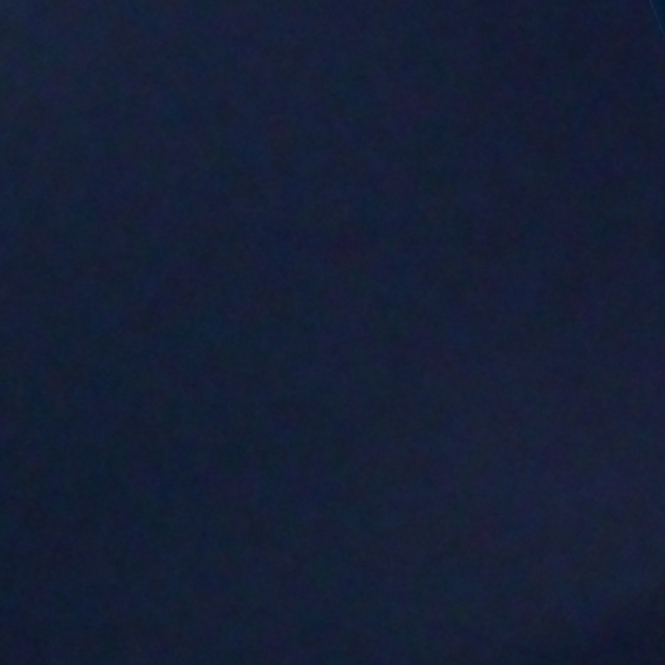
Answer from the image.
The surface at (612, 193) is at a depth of 11 cm.
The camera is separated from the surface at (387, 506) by 11 cm.
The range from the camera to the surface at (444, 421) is 11 cm.
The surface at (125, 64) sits 11 cm from the camera.
